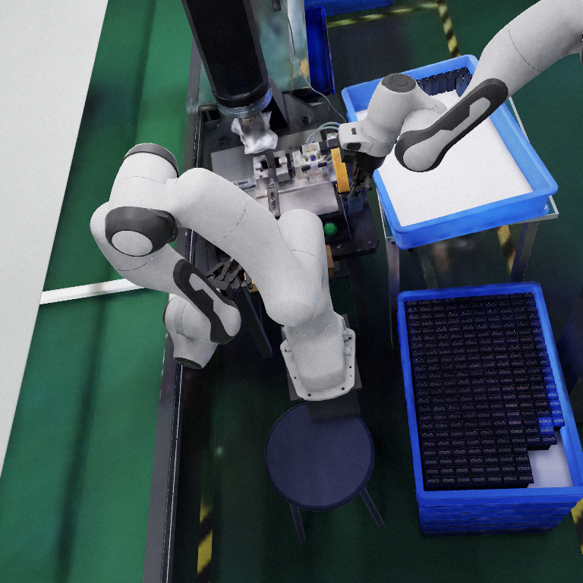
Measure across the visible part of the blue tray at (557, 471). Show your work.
Actual size ≈ 62.9 cm
Opposite edges: (480, 285), (502, 503)
Size in the image = √((502 - 480)² + (503 - 285)²) = 219 px
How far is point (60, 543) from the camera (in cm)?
135.5
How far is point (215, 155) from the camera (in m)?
1.901
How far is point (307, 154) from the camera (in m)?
1.707
